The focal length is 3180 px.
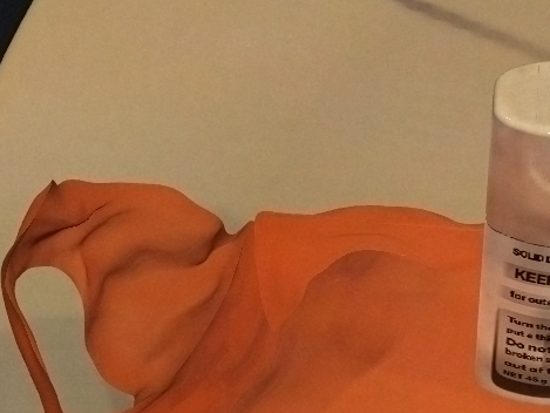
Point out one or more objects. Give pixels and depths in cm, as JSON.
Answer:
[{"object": "white deodorant stick", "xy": [544, 292], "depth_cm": 90.8}]

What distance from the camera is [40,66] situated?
1048 mm

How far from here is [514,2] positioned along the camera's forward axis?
106.7 cm

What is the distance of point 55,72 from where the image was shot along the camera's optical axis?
3.431ft

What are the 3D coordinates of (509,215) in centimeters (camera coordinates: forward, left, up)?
(88.9, -6.5, -0.2)

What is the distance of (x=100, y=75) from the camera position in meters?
1.045

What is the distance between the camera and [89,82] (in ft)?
3.420

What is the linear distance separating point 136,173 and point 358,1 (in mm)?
106

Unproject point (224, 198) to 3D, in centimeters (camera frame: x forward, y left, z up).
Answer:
(100.8, 1.6, 0.2)

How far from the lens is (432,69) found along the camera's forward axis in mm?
1046

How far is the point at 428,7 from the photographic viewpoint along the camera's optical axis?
1066 mm

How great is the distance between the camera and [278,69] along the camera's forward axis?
1.046 metres
